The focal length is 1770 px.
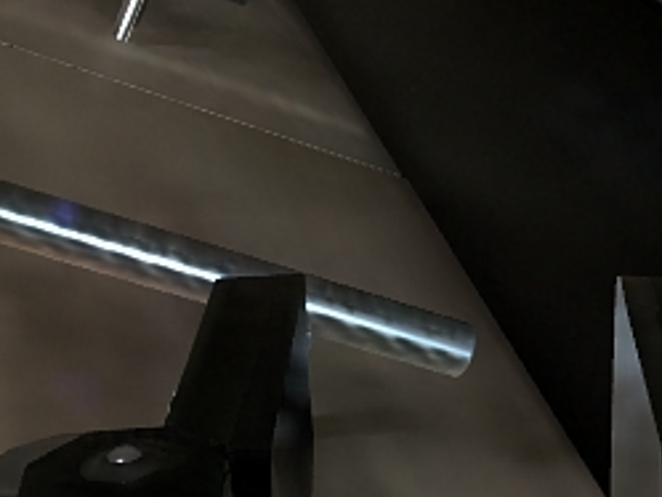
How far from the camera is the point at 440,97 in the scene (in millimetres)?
615

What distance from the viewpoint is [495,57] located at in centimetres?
57.7

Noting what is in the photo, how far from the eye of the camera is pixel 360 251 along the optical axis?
522mm

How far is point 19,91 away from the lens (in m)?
0.531

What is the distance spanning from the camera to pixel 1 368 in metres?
0.362

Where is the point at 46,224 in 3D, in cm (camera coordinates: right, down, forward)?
(-5.5, -0.5, 34.6)

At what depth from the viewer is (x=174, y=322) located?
418 millimetres

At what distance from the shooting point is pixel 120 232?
35.1 centimetres

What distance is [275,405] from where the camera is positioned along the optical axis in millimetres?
116

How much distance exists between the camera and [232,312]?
13.3cm

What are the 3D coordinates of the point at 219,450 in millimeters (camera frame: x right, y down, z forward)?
(-6, 11, 102)
